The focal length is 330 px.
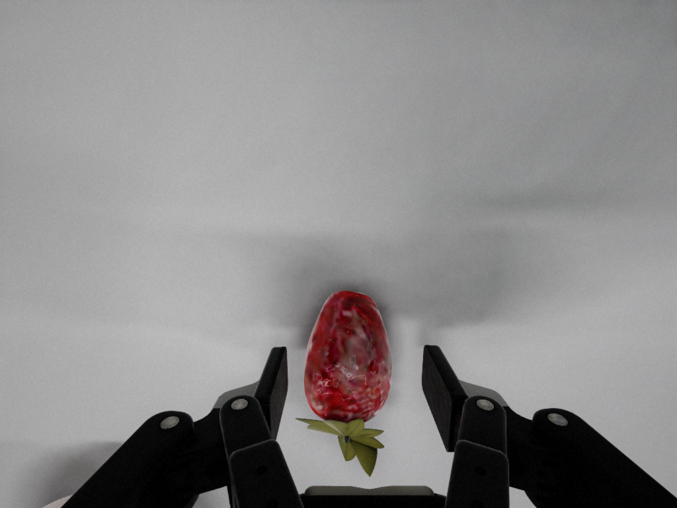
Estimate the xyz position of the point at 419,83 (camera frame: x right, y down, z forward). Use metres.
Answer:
(0.034, -0.072, 0.141)

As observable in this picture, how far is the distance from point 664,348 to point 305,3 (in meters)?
0.235

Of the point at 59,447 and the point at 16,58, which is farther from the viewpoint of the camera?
the point at 59,447

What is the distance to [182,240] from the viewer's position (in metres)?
0.156

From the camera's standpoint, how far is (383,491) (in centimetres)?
7.8

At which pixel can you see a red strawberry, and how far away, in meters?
[349,387], 0.142 meters

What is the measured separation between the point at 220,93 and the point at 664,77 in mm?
186

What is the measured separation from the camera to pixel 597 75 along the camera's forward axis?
14.0 centimetres

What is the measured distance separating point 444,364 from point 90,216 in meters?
0.167

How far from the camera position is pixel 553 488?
0.094 meters

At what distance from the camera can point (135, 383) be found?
17.4 cm

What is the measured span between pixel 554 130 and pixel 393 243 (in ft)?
0.276

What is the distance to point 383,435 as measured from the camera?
0.182 m

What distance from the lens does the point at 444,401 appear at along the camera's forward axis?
0.385ft

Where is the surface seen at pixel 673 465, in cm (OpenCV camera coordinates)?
(18.8, 11.9, 18.8)

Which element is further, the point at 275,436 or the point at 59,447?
the point at 59,447

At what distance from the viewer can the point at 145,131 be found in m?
0.145

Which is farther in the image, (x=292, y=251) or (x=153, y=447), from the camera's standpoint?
(x=292, y=251)
